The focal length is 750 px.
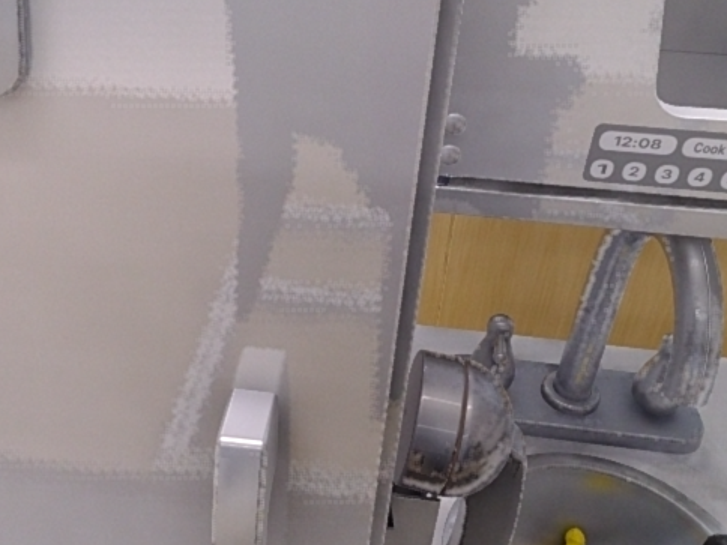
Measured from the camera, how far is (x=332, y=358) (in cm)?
16.9

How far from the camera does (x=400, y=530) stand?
0.261 meters

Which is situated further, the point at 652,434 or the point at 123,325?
the point at 652,434

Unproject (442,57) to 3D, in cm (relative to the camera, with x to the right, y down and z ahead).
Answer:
(1.4, -3.9, 13.8)

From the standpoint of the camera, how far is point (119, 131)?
139 mm

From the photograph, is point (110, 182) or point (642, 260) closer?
point (110, 182)

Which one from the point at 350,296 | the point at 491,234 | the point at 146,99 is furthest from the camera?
the point at 491,234

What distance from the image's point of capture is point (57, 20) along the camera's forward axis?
127mm

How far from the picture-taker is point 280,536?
20.9 centimetres

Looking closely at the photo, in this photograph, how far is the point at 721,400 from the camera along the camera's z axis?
19.72 inches

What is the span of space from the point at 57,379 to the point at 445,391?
0.117 meters

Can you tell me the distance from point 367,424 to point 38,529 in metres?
0.110

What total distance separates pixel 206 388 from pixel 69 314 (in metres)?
0.036

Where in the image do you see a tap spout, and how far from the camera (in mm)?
(690,349), 323 mm

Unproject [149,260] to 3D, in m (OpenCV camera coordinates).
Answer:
(-0.045, -0.003, 0.157)

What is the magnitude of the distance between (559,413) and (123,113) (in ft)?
1.248

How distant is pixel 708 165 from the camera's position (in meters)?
0.259

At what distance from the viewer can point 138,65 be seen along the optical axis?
0.131m
